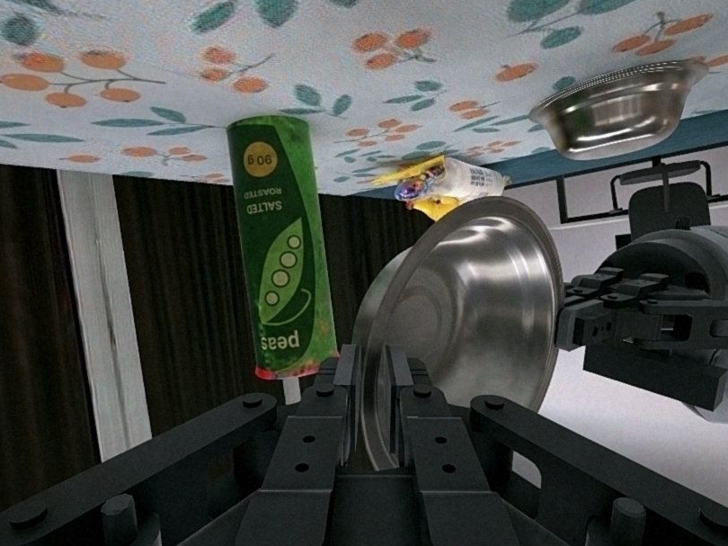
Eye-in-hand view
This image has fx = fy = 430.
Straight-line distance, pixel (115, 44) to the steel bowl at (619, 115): 0.333 m.
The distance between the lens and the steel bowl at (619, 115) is 0.322 m.
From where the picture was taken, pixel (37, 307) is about 0.535 m away.
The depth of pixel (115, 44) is 0.206 m.
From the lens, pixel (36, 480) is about 0.530 m away.
